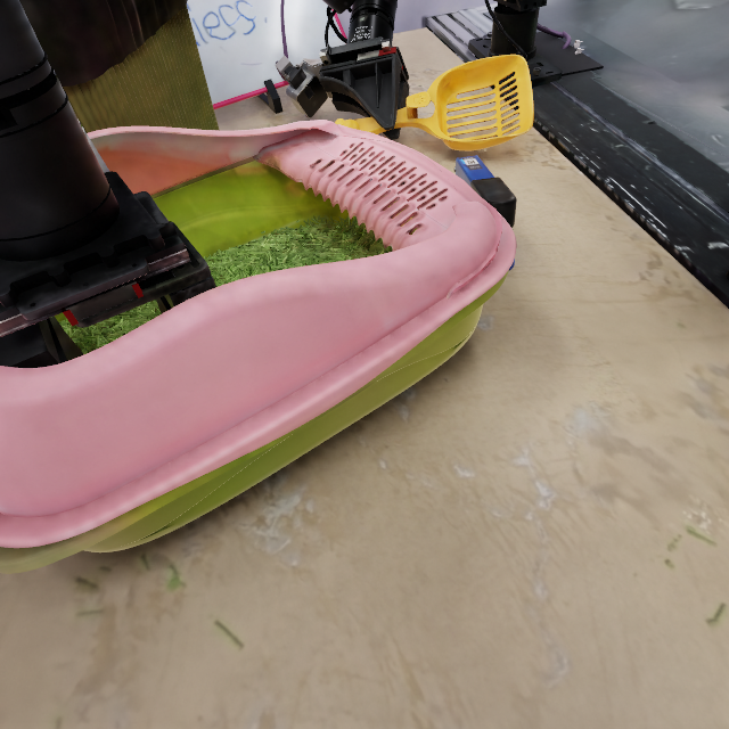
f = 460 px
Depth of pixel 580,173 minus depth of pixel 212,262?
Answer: 6.6 centimeters, approximately.
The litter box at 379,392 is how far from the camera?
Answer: 29.8 centimeters, roughly.
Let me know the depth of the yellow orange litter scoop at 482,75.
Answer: Roughly 54.9 centimeters from the viewpoint.
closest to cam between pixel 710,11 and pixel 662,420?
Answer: Pixel 662,420, I think.
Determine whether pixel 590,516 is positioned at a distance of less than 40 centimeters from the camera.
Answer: yes
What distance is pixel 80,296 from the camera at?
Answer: Its depth is about 18.5 centimeters.
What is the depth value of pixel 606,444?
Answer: About 29.5 centimeters from the camera.
